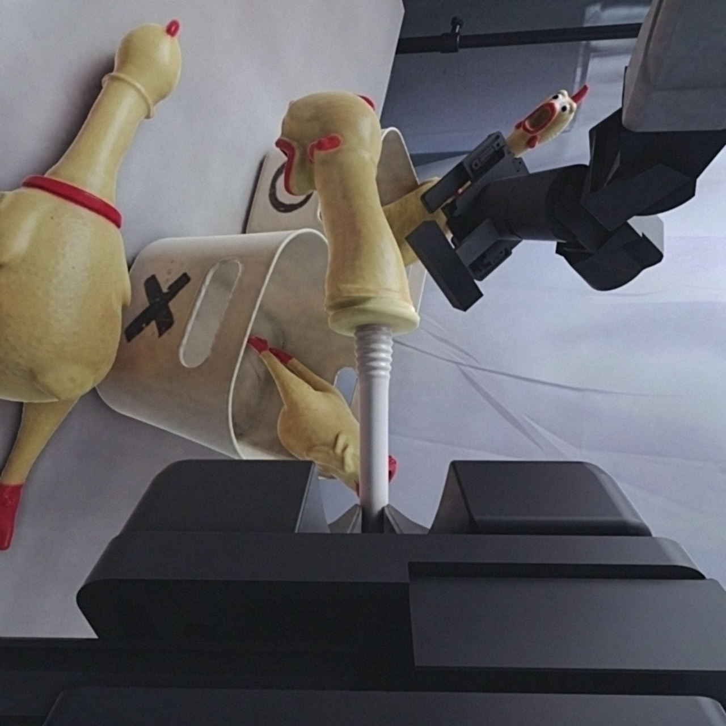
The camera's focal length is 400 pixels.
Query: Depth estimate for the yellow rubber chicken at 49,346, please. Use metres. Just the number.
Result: 0.210
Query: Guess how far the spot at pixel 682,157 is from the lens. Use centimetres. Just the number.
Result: 24.4
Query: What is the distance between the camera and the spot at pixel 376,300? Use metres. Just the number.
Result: 0.152
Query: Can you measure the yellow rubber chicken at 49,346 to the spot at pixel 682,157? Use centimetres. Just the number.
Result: 37.7
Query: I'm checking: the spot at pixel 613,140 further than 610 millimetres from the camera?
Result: Nope
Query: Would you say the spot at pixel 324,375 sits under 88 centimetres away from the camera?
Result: Yep
